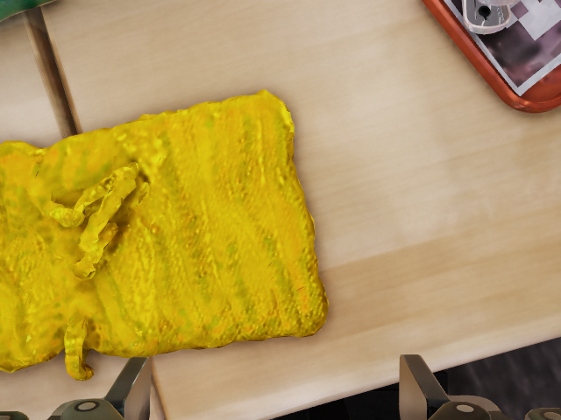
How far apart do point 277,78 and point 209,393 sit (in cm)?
23.6

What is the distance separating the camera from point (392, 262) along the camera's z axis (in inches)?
16.29

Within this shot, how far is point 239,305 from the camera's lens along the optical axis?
40.3 centimetres

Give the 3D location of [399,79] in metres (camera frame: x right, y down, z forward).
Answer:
(0.085, -0.094, 0.405)

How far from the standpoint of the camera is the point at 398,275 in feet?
1.360

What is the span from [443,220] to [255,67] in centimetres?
17.5

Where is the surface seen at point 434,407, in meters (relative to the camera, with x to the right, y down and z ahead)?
(0.039, 0.050, 0.142)

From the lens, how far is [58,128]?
1.322 feet

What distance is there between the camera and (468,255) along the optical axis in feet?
1.359

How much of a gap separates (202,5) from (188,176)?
0.122 meters

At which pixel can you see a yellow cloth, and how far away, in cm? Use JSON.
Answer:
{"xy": [113, 230], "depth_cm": 38.0}

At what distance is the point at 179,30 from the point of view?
15.75 inches

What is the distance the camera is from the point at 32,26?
405 millimetres

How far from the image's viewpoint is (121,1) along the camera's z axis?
1.306ft

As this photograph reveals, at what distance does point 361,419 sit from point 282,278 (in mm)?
1035
